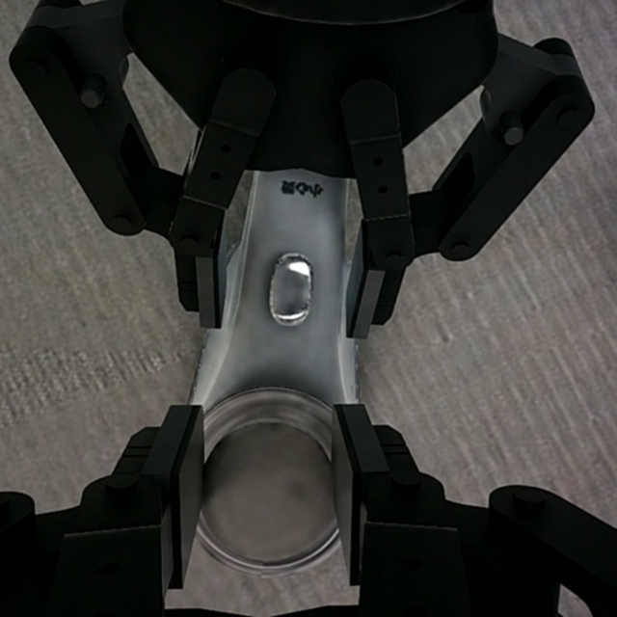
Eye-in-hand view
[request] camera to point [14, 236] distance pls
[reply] 11 inches
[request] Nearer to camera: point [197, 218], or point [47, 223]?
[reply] Point [197, 218]
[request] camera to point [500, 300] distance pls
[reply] 12 inches
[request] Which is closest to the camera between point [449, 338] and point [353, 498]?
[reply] Point [353, 498]
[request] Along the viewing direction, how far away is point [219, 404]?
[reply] 8 inches
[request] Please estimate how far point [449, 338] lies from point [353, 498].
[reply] 7 inches
